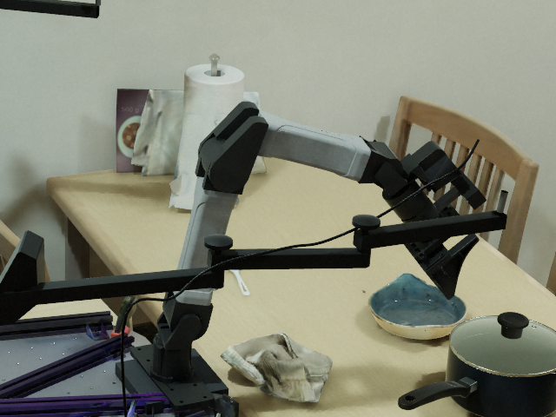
sensor-to-black pot at (483, 389) distance (cm) = 277
camera depth of the blue bowl at (427, 320) (cm) = 309
camera depth of the spot at pixel (182, 263) (cm) = 261
the towel at (276, 374) distance from viewpoint (cm) = 278
closest to lens, the glass lid at (516, 354) or the spot at pixel (11, 72) = glass lid at (516, 354)
range to the spot at pixel (254, 247) (cm) = 335
the spot at pixel (413, 44) distance from viewpoint (cm) = 393
distance from camera to the spot at pixel (123, 80) (cm) = 364
